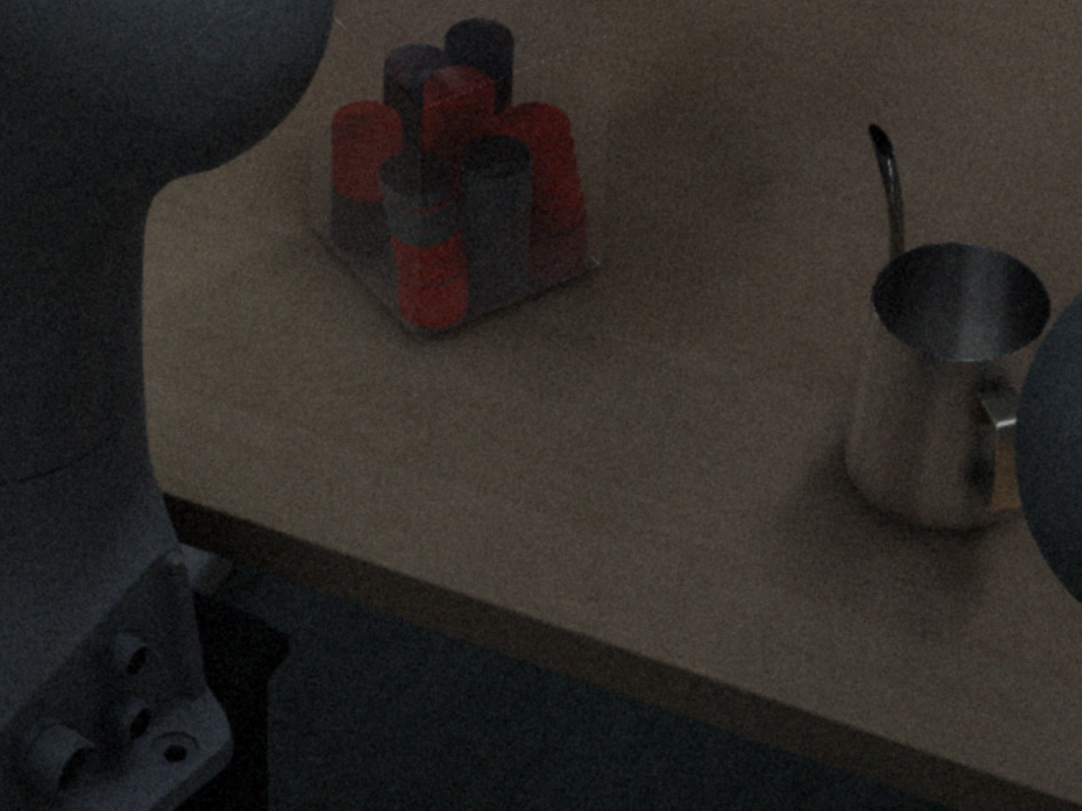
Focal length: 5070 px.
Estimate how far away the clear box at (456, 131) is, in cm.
194.6
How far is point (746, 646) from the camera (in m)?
1.797
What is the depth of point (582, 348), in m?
1.911
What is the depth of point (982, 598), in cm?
181.7
